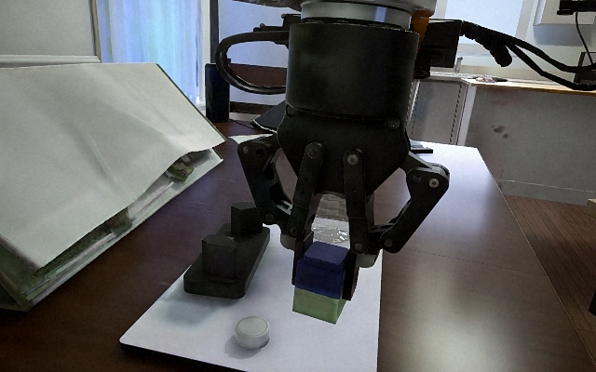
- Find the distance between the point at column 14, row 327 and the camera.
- 32.6 centimetres
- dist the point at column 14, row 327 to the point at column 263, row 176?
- 25.1 centimetres
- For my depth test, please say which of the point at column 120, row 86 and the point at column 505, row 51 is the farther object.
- the point at column 120, row 86
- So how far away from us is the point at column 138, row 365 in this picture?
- 29.6 centimetres
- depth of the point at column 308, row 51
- 21.0 centimetres
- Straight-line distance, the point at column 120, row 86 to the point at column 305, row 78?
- 50.4 centimetres
